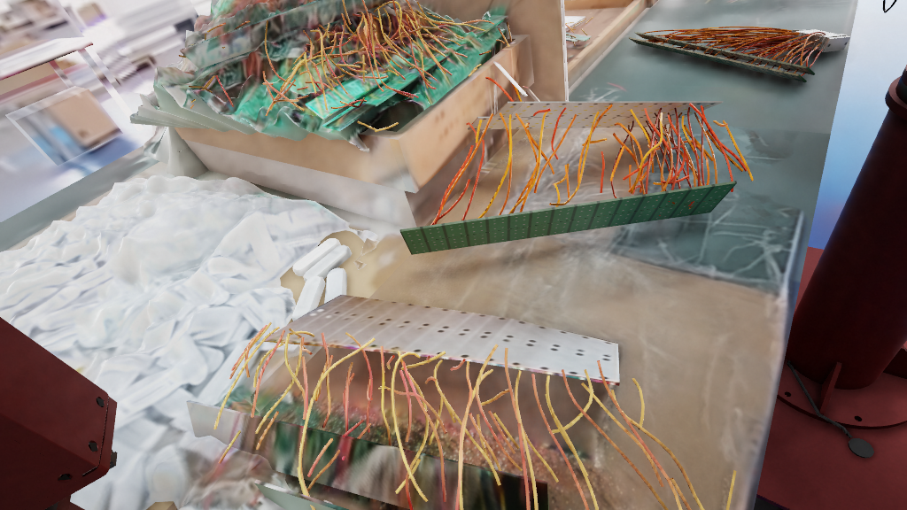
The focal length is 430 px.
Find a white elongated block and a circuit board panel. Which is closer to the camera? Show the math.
White elongated block: at (314, 271), depth ≈ 44.6 cm
Circuit board panel: at (495, 235), depth ≈ 38.2 cm
Comparison: 38.2 < 44.6
Closer to the camera: circuit board panel
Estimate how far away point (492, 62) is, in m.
0.476
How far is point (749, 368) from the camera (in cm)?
28.5
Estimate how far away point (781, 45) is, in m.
0.551
